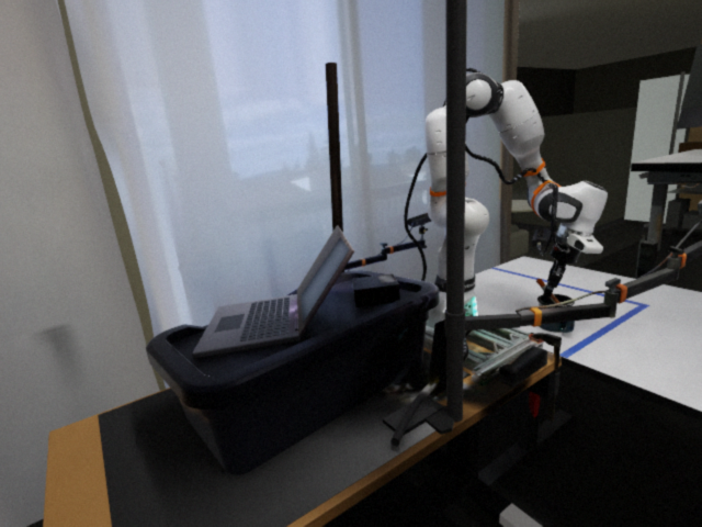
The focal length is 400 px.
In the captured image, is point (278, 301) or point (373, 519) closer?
point (278, 301)

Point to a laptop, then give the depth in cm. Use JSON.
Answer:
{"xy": [229, 322], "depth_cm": 98.2}

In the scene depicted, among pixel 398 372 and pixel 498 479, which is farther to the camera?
pixel 498 479

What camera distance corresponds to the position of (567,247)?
1195mm

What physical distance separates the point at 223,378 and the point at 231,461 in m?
0.19

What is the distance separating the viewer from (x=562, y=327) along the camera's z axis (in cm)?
121.7

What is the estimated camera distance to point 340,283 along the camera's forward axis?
1.25m

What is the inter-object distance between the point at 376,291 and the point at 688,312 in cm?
107.6

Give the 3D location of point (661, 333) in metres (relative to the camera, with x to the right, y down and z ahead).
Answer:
(0.927, 0.208, 1.181)

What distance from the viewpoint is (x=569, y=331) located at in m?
1.19

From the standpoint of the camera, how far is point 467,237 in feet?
3.64

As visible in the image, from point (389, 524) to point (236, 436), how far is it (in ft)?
2.46

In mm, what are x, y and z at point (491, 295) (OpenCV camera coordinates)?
(551, 127, 1551)

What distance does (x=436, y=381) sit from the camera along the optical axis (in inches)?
38.45

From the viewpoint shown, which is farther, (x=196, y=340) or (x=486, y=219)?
(x=486, y=219)

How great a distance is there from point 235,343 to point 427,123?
76.1 cm

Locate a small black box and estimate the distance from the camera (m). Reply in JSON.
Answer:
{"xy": [370, 290], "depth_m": 1.007}

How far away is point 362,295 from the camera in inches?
39.73

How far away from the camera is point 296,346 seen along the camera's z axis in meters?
0.79
